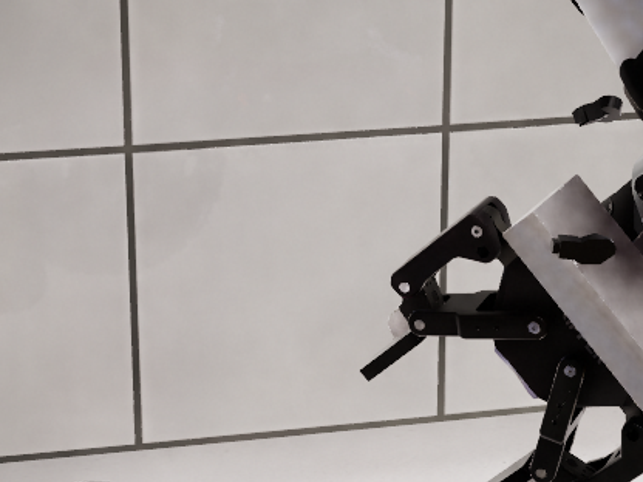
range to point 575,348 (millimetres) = 970
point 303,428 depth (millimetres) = 1423
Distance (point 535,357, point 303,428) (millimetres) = 461
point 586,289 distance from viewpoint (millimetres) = 860
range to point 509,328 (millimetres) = 973
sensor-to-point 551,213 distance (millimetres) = 864
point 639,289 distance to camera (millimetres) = 870
